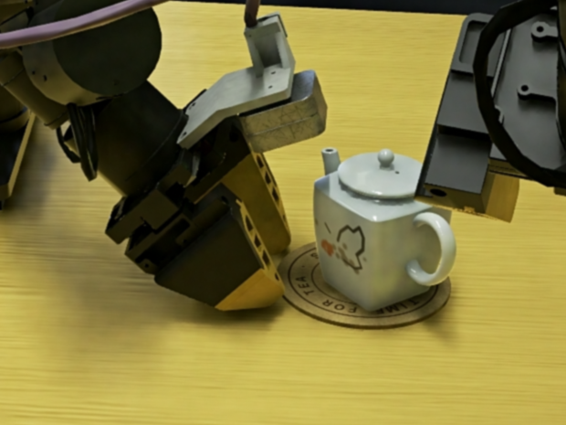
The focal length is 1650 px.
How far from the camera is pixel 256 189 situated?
0.959 m

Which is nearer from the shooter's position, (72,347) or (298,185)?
(72,347)

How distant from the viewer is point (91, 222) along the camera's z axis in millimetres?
1002

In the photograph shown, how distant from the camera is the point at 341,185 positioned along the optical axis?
0.903m

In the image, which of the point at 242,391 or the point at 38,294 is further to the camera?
the point at 38,294

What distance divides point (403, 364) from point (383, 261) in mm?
57

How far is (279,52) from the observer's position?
0.894 meters

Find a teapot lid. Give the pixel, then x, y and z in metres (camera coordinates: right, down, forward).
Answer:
(356, 174), at (0.040, -0.021, 0.899)

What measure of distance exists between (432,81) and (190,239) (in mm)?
382

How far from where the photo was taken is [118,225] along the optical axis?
883mm

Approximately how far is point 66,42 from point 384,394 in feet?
0.794

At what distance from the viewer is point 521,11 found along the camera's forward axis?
46.9 cm

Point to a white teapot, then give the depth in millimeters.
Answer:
(354, 261), 902 millimeters

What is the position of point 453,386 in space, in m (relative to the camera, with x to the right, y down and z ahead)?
(0.088, 0.090, 0.862)

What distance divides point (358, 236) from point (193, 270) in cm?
9.0

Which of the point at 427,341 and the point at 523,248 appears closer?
the point at 427,341

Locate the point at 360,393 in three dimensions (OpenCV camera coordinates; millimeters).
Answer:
(40, 93, 852)

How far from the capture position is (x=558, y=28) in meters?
0.486

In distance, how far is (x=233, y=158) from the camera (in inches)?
37.48
